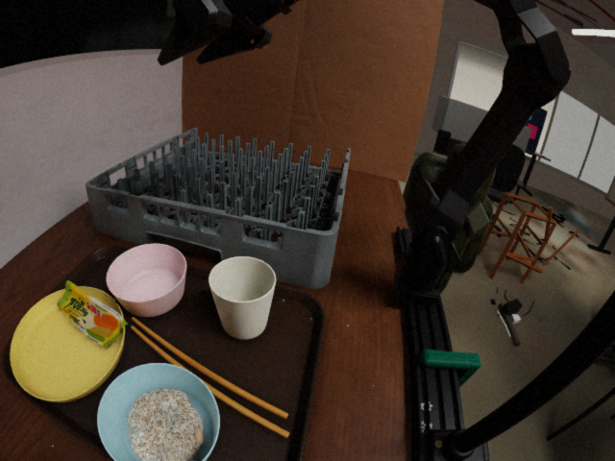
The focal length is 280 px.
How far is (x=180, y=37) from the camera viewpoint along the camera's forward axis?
0.223m

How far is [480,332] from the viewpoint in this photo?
1304 millimetres

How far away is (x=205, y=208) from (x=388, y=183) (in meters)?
0.622

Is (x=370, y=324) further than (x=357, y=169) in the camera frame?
No

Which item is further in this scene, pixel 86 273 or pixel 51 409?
pixel 86 273

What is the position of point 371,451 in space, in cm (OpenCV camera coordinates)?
(6.6, 23.0, 22.5)

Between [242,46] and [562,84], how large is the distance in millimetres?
401

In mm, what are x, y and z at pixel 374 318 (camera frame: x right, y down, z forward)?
(97, 128, 391)

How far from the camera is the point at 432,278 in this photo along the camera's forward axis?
36.7cm

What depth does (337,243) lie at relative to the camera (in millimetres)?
543

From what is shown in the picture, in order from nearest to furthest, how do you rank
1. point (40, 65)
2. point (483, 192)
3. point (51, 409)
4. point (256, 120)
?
point (51, 409) → point (40, 65) → point (256, 120) → point (483, 192)

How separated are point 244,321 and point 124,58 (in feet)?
2.397

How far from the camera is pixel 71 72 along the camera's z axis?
394 millimetres

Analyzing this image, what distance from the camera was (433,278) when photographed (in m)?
0.367

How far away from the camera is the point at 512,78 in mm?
237

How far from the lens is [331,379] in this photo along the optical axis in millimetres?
301

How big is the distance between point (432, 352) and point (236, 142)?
720mm
